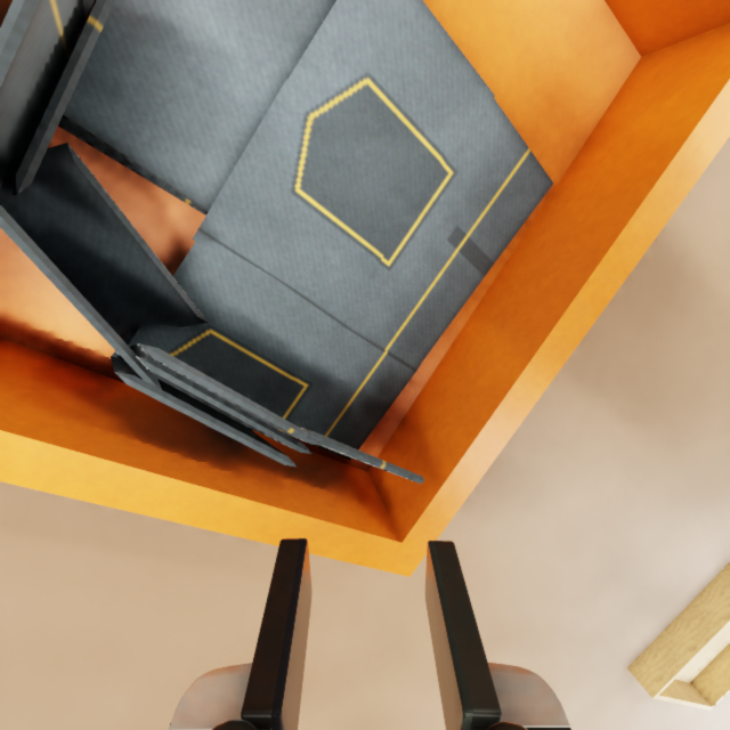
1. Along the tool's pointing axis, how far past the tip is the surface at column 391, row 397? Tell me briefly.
0.16 m or so.
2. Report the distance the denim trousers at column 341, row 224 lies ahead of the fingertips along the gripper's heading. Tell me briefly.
Looks like 0.14 m.
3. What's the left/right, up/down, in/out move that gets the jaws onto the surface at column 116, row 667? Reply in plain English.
To get to the surface at column 116, row 667: 0.19 m left, 0.23 m down and 0.11 m forward.
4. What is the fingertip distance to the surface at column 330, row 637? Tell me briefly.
It measures 0.31 m.
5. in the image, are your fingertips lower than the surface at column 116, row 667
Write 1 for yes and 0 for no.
0.
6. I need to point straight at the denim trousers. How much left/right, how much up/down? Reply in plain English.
Needs 0.01 m left and 0.08 m up to point at the denim trousers.
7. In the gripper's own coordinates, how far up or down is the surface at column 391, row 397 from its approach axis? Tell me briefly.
It's 0.03 m down in the gripper's frame.
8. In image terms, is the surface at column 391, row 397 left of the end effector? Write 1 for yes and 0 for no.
0
